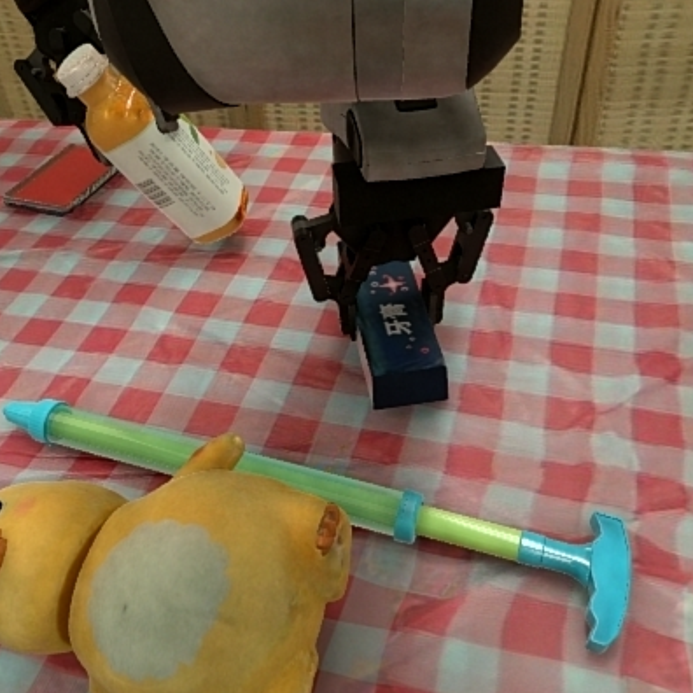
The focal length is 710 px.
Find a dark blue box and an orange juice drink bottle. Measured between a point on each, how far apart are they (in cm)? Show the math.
Dark blue box: at (401, 308), depth ≈ 51.6 cm
Orange juice drink bottle: at (168, 181), depth ≈ 58.0 cm
Difference across the image ≈ 21.3 cm
Depth difference = 58.0 - 51.6 = 6.4 cm
Straight-line distance = √(difference across the image² + depth difference²) = √(21.3² + 6.4²) = 22.2 cm
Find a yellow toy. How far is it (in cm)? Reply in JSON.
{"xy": [207, 669], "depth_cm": 29.7}
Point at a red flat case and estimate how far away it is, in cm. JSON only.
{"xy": [79, 168], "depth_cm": 77.1}
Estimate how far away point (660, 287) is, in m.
0.582
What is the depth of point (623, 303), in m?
0.573
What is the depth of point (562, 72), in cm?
96.0
